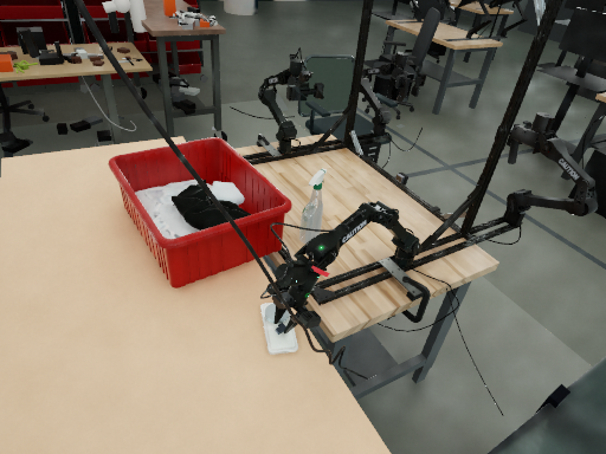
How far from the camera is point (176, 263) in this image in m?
1.228

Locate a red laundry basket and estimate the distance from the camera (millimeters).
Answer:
(193, 265), 1272 millimeters

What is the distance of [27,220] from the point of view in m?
1.487

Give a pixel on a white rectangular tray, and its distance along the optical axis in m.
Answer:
(275,339), 1.156 m

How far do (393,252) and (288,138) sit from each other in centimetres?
83.8

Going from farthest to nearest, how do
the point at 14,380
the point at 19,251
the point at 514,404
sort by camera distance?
the point at 514,404, the point at 19,251, the point at 14,380

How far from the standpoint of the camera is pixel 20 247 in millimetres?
1373

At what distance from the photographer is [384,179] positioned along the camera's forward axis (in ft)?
6.665

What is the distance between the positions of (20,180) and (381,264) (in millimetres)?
1474

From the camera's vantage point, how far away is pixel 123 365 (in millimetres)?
1063

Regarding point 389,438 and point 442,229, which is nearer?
point 442,229

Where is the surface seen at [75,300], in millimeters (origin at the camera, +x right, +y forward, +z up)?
(-667, 1217, -217)

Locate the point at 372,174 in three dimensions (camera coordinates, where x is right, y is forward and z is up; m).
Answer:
(0.343, 2.059, 0.261)

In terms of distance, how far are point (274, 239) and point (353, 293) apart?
326 mm

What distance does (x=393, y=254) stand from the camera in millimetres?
1575

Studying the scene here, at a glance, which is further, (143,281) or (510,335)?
(510,335)

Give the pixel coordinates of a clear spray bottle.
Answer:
[313,216]

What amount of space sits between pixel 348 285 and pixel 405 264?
225 mm

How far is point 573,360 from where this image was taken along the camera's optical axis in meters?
2.255

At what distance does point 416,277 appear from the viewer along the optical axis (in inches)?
58.50
